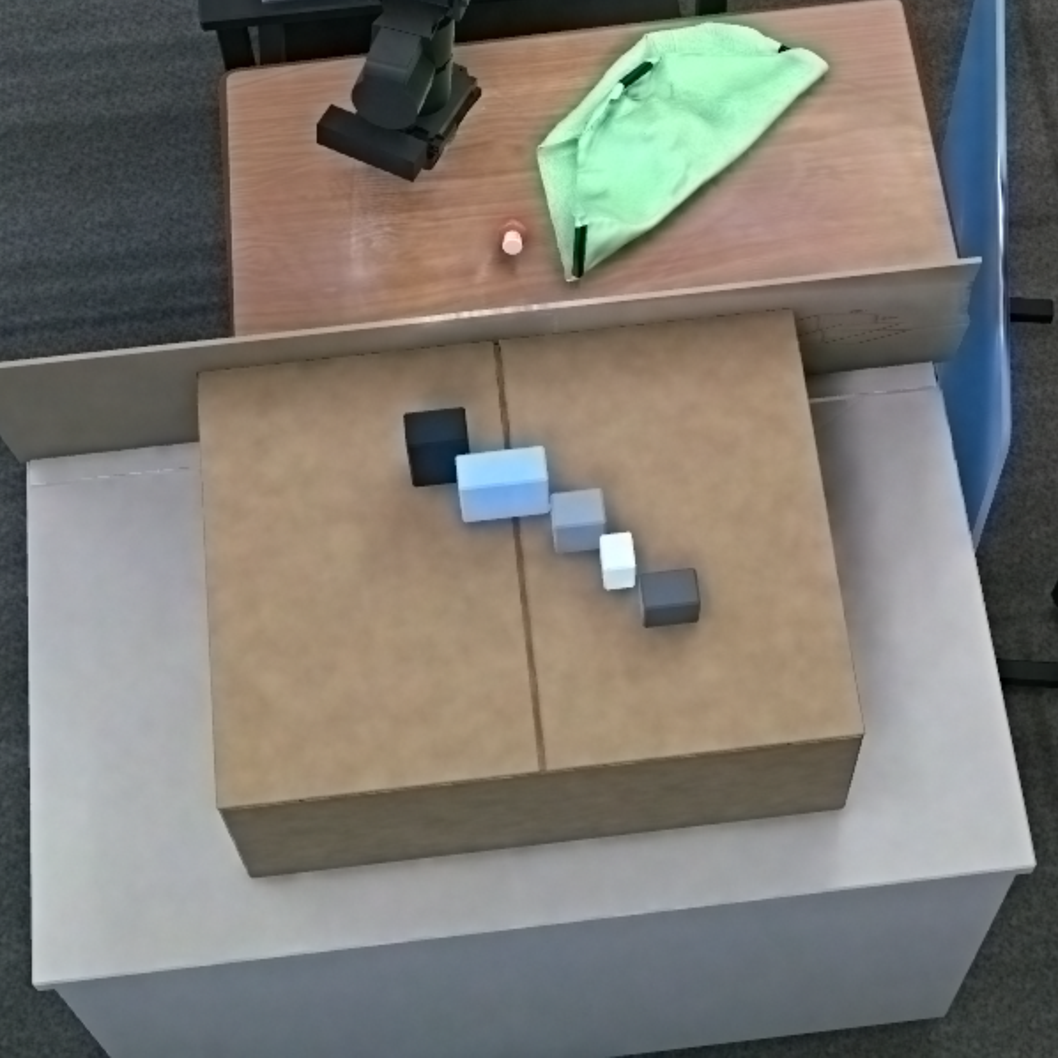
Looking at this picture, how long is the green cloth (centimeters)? 27
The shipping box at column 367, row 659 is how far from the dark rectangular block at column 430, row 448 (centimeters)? 17
